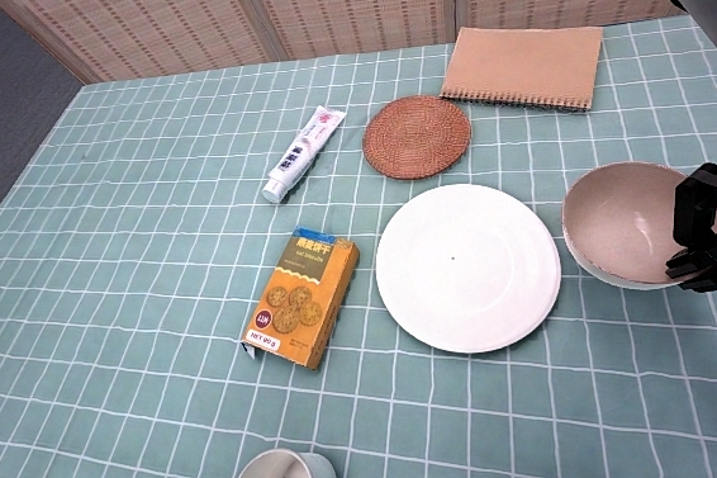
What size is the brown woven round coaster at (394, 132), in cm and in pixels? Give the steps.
True size ≈ 15.7 cm
Edges: (363, 137), (471, 137)
Apparent size = 471 - 363 = 108 px
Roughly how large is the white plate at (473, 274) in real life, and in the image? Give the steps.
True size ≈ 20.5 cm
Edges: (376, 268), (560, 268)
Apparent size = 560 - 376 = 184 px
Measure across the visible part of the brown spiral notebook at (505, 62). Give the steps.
True size ≈ 20.9 cm
Edges: (450, 58), (596, 69)
Apparent size = √((596 - 450)² + (69 - 58)²) = 146 px
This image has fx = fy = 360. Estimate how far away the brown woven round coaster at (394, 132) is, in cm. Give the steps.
Distance = focal length · true size / apparent size = 360 · 15.7 / 108 = 52.3 cm
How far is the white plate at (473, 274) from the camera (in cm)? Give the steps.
Distance = focal length · true size / apparent size = 360 · 20.5 / 184 = 40.1 cm
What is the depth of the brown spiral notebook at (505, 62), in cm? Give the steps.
Distance = focal length · true size / apparent size = 360 · 20.9 / 146 = 51.5 cm
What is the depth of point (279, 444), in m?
0.380
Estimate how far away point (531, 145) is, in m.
0.490
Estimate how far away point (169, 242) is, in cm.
54.0
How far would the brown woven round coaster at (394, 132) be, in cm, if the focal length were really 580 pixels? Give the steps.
Distance = focal length · true size / apparent size = 580 · 15.7 / 108 = 84.3 cm
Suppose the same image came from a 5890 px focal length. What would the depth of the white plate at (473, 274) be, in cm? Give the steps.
Distance = focal length · true size / apparent size = 5890 · 20.5 / 184 = 656.2 cm
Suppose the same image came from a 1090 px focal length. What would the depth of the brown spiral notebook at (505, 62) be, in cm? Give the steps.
Distance = focal length · true size / apparent size = 1090 · 20.9 / 146 = 156.0 cm
